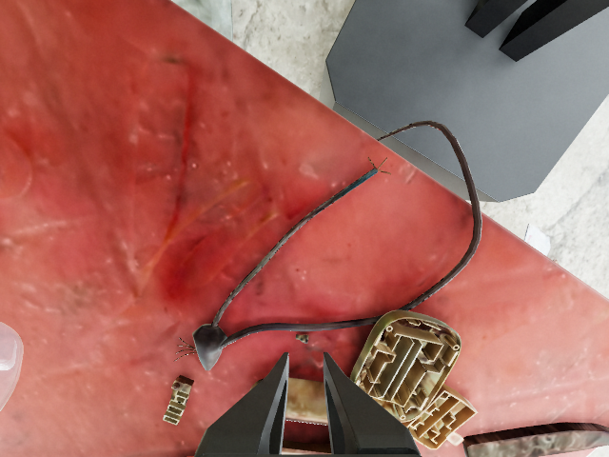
Input: Which would the camera see as farther away: the small contact strip at (181, 398) or the surface at (358, 29)? Tell me briefly.
Output: The surface at (358, 29) is deeper.
Input: Please give distance of the dark grey electric cable at (210, 336) from the small contact strip at (181, 398). Tell me briefly.
Output: About 6.2cm apart.
Input: Camera distance of the surface at (112, 90)? Tell me briefly.
Output: About 11.6cm.
Input: How far is the dark grey electric cable at (210, 336) from me, looking through this camera? Tell me briefly.
Output: The depth is 13.8cm.
Input: What distance separates the surface at (494, 136) from the camera? Tell me briefly.
Output: 48.1cm, roughly.
Input: What's the depth of the surface at (140, 368) in this frame? Tell me briefly.
Output: Close to 15.2cm.
